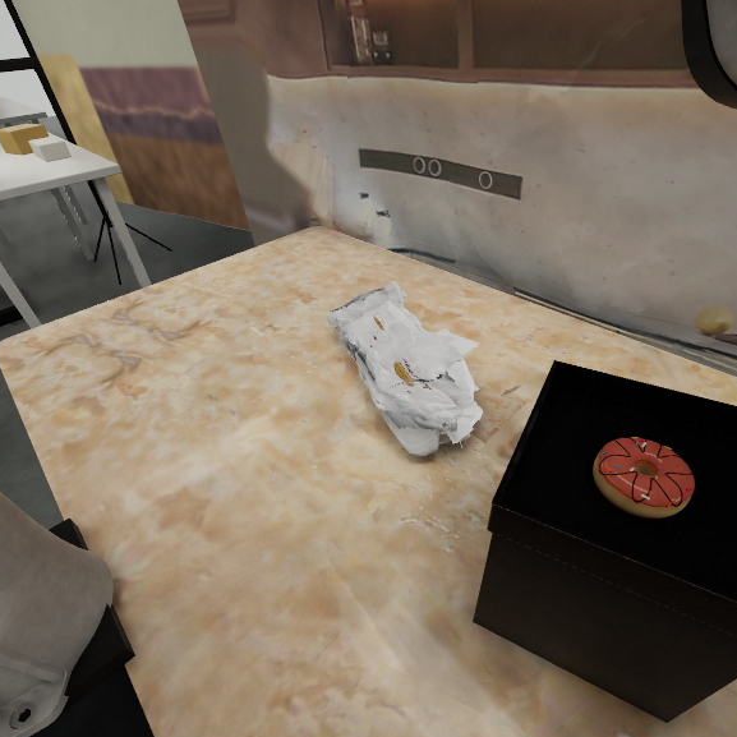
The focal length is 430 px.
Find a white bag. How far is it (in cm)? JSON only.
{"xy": [414, 405], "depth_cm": 52.5}
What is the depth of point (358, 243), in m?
0.980
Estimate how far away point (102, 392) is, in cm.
62.8
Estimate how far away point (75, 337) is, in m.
0.744
